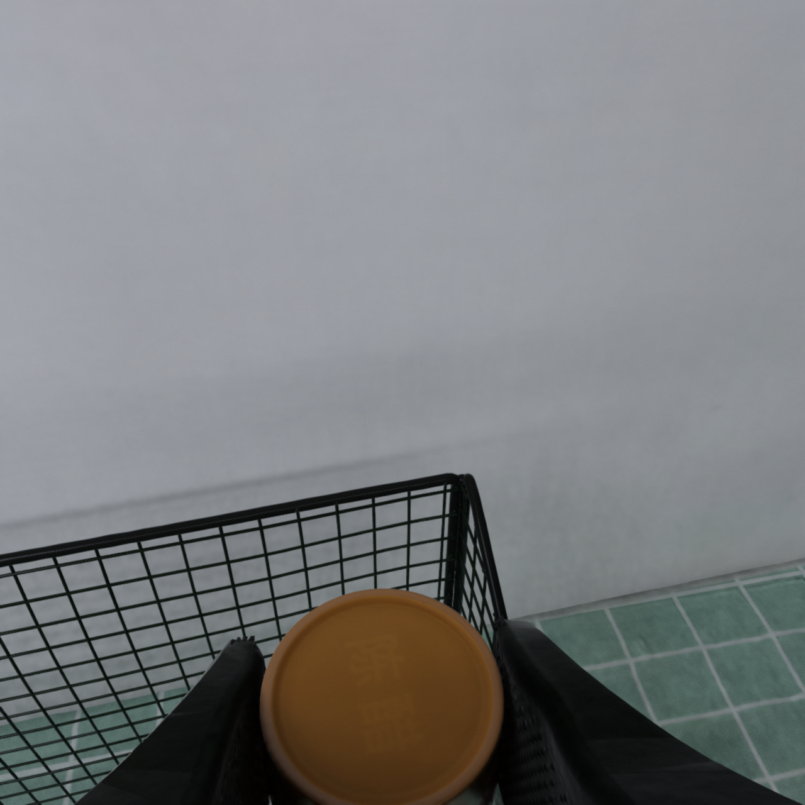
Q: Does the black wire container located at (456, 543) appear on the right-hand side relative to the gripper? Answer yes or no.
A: Yes.
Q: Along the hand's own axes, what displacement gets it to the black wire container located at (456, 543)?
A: 1.4 in to the right; 1.9 in down; 6.1 in forward.
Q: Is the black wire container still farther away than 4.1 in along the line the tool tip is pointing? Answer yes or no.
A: Yes.
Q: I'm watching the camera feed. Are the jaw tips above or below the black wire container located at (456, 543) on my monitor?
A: Below.
